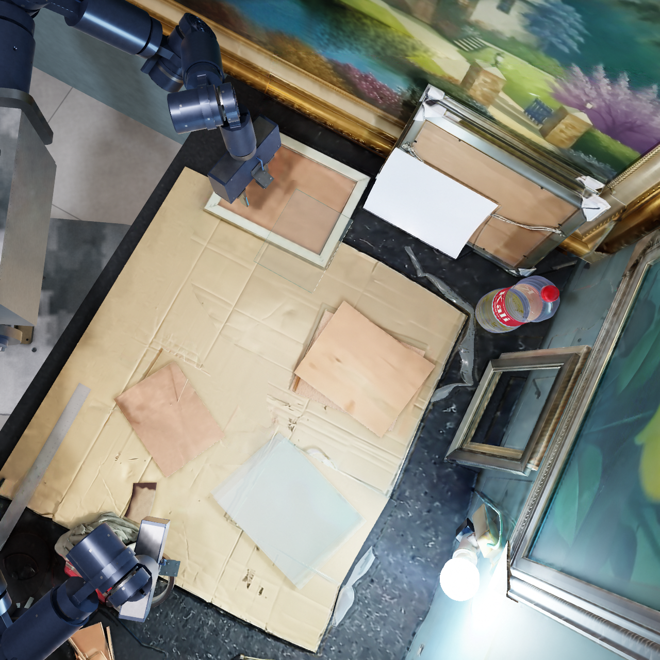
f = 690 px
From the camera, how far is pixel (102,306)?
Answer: 150 cm
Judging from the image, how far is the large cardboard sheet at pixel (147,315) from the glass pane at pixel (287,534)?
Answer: 56 cm
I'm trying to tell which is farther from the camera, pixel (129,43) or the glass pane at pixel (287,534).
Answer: the glass pane at pixel (287,534)
